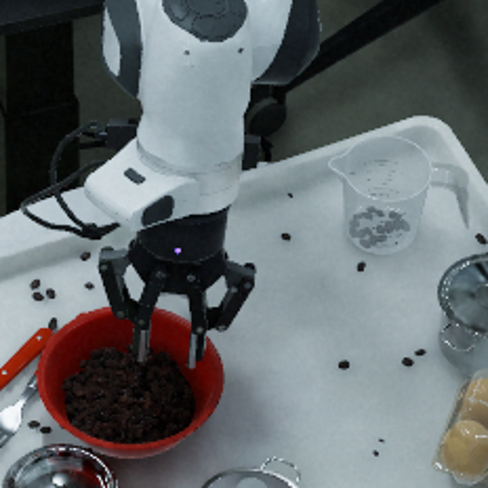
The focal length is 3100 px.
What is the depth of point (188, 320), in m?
2.75
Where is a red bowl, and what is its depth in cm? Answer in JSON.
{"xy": [104, 333], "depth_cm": 276.7}
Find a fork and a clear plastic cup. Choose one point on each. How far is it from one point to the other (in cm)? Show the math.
Fork: at (5, 417), depth ≈ 274.1 cm
Clear plastic cup: at (375, 184), depth ≈ 291.0 cm
Gap across the image ≈ 39.6 cm
Depth gap = 291.0 - 274.1 = 16.9 cm
Straight-line distance = √(gap across the image² + depth gap²) = √(39.6² + 16.9²) = 43.1 cm
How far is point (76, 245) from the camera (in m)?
2.87
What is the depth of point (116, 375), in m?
2.75
